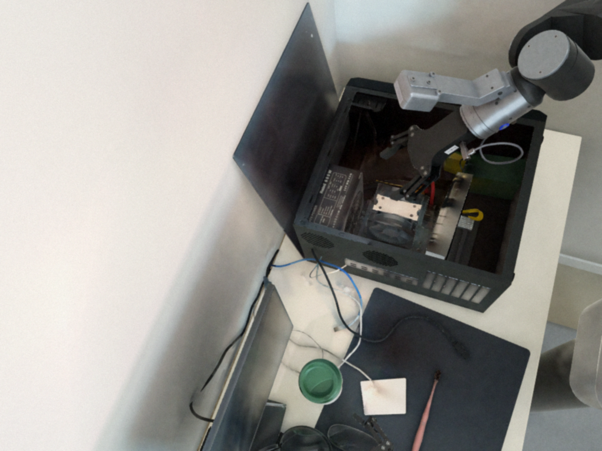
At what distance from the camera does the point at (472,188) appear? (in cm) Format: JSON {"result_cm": 105.0}
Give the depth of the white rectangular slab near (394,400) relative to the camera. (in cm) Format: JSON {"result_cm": 96.3}
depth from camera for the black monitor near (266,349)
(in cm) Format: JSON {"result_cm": 80.4}
